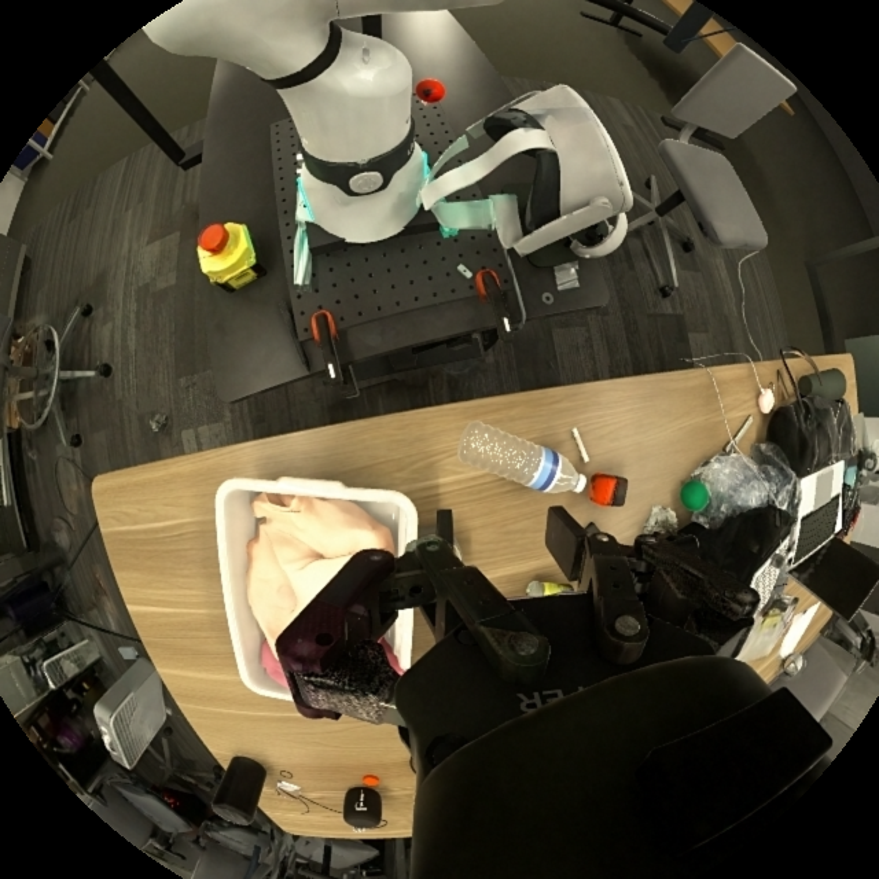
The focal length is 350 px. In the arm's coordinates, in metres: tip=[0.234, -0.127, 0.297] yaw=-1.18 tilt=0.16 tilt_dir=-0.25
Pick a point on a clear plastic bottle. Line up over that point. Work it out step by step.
Clear plastic bottle: pixel (540, 469)
Where the gripper would land: (436, 456)
Offset right in the picture ~ 0.135 m
Offset up in the picture ~ -0.013 m
Picture right, in the arm's axes = (cos(yaw), sin(yaw)) = (cos(-1.18), sin(-1.18)) = (0.381, -0.925)
Picture up, in the arm's axes = (-sin(yaw), cos(yaw)) = (0.925, 0.381)
Move = offset right * picture right + offset up * picture up = 0.135 * (0.381, -0.925) + (-0.013) * (0.925, 0.381) = (0.039, -0.130) m
Goal = tip + move = (0.234, -0.127) + (0.039, -0.130) = (0.273, -0.257) m
Length of the move = sqrt(0.039**2 + (-0.130)**2) = 0.136 m
Lined up already (within 0.02 m)? 0.136 >= 0.02, so no
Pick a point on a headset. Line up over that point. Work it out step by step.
Headset: pixel (563, 131)
Where the gripper would land: (436, 456)
Offset right in the picture ~ 0.102 m
Offset up in the picture ~ 0.346 m
Picture right, in the arm's axes = (cos(yaw), sin(yaw)) = (cos(-1.18), sin(-1.18)) = (0.381, -0.925)
Picture up, in the arm's axes = (-sin(yaw), cos(yaw)) = (0.925, 0.381)
Move = offset right * picture right + offset up * picture up = 0.102 * (0.381, -0.925) + 0.346 * (0.925, 0.381) = (0.359, 0.037) m
Goal = tip + move = (0.234, -0.127) + (0.359, 0.037) = (0.593, -0.090) m
Length of the move = sqrt(0.359**2 + 0.037**2) = 0.361 m
Lined up already (within 0.02 m)? 0.361 >= 0.02, so no
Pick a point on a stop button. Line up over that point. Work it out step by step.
Stop button: pixel (242, 260)
Where the gripper would land: (436, 456)
Offset right in the picture ~ -0.262 m
Offset up in the picture ~ 0.262 m
Picture right, in the arm's axes = (cos(yaw), sin(yaw)) = (cos(-1.18), sin(-1.18)) = (0.381, -0.925)
Picture up, in the arm's axes = (-sin(yaw), cos(yaw)) = (0.925, 0.381)
Move = offset right * picture right + offset up * picture up = -0.262 * (0.381, -0.925) + 0.262 * (0.925, 0.381) = (0.143, 0.342) m
Goal = tip + move = (0.234, -0.127) + (0.143, 0.342) = (0.377, 0.215) m
Length of the move = sqrt(0.143**2 + 0.342**2) = 0.371 m
Lined up already (within 0.02 m)? 0.371 >= 0.02, so no
